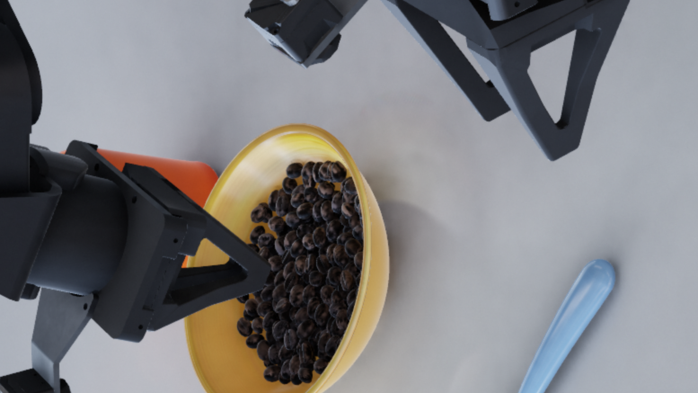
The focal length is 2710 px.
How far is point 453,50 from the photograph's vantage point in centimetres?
111.4

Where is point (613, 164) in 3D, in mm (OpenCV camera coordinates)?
(122, -15, 1255)

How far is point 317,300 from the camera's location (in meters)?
1.36

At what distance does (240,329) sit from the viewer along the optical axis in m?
1.41

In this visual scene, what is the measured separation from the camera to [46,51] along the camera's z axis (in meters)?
1.67

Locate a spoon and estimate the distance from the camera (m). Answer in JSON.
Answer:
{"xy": [577, 317], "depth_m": 1.240}

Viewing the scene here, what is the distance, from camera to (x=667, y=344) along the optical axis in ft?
3.95

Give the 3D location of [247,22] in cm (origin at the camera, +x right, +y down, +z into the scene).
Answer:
(-5.6, -9.7, 150.9)

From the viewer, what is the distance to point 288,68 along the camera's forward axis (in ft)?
4.82

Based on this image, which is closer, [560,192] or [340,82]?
[560,192]

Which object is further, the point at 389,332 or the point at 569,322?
the point at 389,332

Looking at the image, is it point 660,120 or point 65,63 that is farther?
point 65,63

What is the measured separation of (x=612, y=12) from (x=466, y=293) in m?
0.29

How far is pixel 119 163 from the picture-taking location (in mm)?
1464

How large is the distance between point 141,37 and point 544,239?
0.39 metres

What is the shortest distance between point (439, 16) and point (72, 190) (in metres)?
0.27

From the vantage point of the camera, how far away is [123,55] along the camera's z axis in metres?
1.60

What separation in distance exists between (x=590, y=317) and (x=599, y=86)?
112mm
